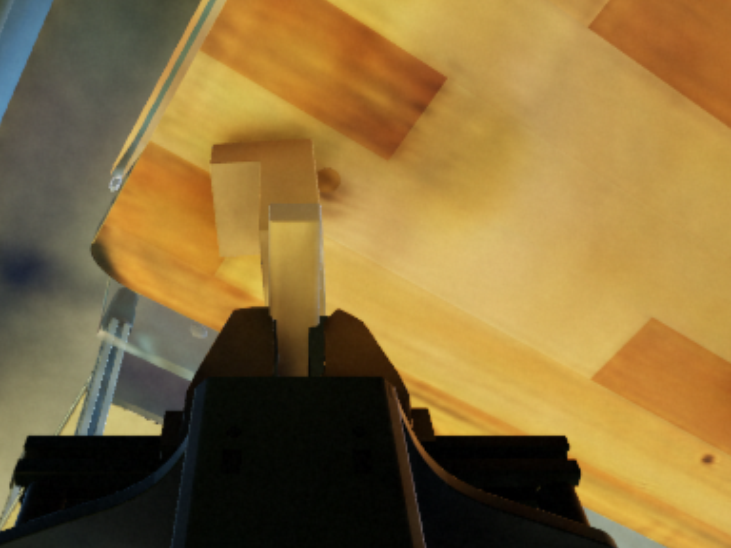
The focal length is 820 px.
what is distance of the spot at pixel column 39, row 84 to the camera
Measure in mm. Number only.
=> 753
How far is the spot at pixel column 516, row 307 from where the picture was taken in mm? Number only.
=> 277
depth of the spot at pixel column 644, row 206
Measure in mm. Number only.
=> 263
